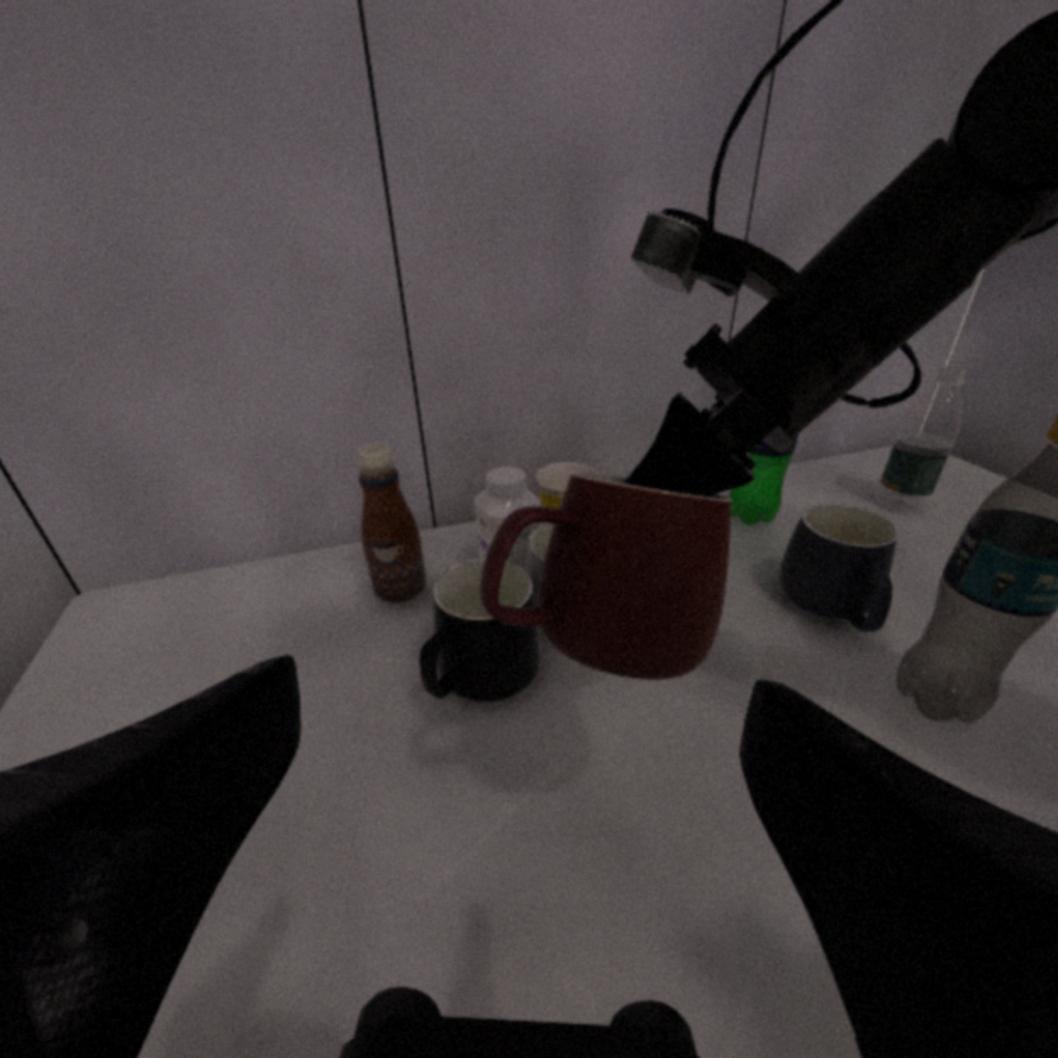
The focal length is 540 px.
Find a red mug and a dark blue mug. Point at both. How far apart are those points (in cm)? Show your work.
Red mug: pixel (665, 599), depth ≈ 23.2 cm
Dark blue mug: pixel (828, 562), depth ≈ 49.0 cm
Difference across the image ≈ 21.8 cm
Depth difference = 49.0 − 23.2 = 25.8 cm
Straight-line distance = √(difference across the image² + depth difference²) = √(21.8² + 25.8²) = 33.8 cm
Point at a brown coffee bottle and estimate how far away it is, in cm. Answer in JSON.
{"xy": [390, 558], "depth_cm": 53.1}
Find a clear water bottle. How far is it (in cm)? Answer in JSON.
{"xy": [936, 431], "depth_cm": 62.3}
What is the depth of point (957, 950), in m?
0.06
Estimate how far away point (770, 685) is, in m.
0.11
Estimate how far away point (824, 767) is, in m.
0.09
